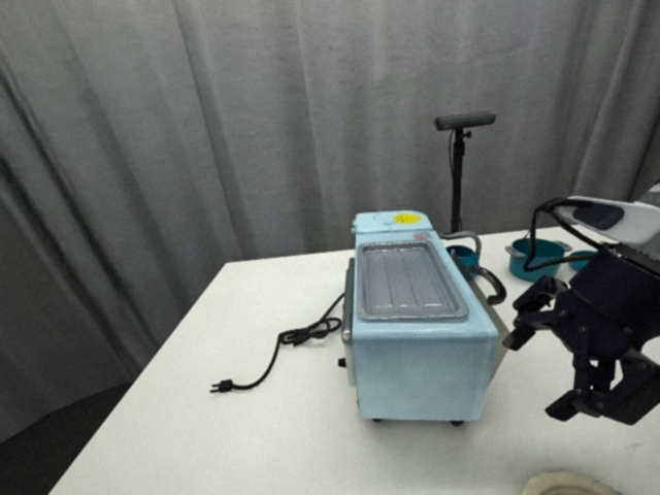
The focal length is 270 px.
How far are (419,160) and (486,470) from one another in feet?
3.100

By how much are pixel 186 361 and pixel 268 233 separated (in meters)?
0.694

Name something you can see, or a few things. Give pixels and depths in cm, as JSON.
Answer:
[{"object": "grey tray", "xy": [416, 267], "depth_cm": 46.9}, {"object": "light blue toaster oven", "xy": [457, 386], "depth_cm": 36.2}]

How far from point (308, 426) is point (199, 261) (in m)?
1.059

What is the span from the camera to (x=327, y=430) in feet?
1.423

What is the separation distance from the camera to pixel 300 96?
3.176 ft

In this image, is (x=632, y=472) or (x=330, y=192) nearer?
(x=632, y=472)

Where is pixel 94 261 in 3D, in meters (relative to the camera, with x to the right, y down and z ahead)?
(-1.086, 0.064, 1.224)

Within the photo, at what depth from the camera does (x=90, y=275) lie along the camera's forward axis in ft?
4.069

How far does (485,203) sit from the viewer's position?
3.633 feet

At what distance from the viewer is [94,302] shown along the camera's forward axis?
52.35 inches

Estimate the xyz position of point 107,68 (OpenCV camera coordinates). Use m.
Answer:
(-0.779, -0.627, 0.930)

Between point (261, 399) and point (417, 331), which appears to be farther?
point (261, 399)

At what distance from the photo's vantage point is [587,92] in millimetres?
915

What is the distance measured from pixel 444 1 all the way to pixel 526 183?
2.301 feet

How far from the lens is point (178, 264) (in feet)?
4.212

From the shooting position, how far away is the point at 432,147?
1017 millimetres
